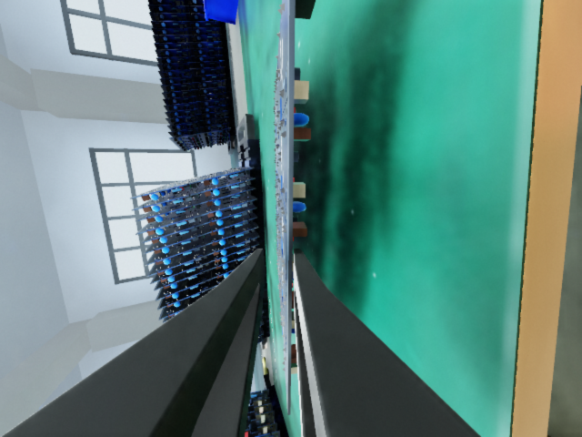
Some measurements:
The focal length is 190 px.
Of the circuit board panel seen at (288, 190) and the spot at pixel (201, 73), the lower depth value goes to the circuit board panel seen at (288, 190).
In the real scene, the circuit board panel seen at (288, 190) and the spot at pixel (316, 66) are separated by 11.8 cm, point to point.
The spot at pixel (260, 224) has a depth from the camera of 34.5 cm.
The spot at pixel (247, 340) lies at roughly 6.4 cm from the camera.
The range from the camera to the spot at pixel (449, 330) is 6.9 cm.
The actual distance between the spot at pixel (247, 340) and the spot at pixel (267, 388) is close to 51.0 cm.
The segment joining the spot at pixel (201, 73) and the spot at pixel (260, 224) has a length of 49.9 cm.
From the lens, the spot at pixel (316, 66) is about 13.1 cm away.
